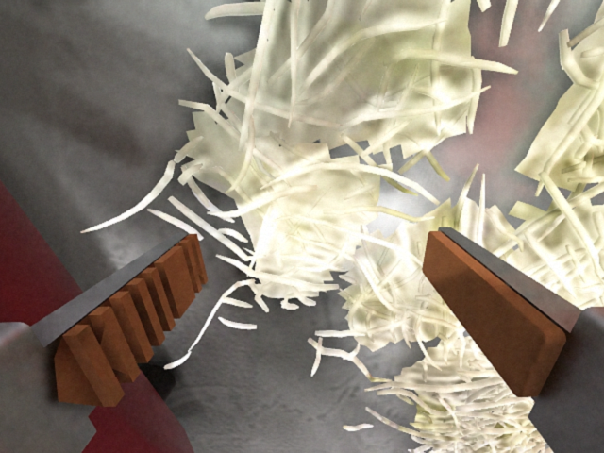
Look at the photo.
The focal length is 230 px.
Q1. depth from camera for the vegetable shred near (188, 227)
A1. 4.6 inches.

Q2. depth from camera for point (168, 444)
A2. 5.2 inches.

Q3. I need to know which of point (32, 405) and point (322, 289) is farther from the camera.
A3. Point (322, 289).

Q4. what is distance of point (204, 381) to the camera
A4. 6.5 inches.

Q5. Please tell me the depth of point (59, 154) as seen from the camera.
A5. 4.4 inches.

Q6. Distance of point (293, 272) from the lens?
A6. 4.6 inches.

Q7. Quick one: depth of point (341, 79)?
A7. 3.3 inches.

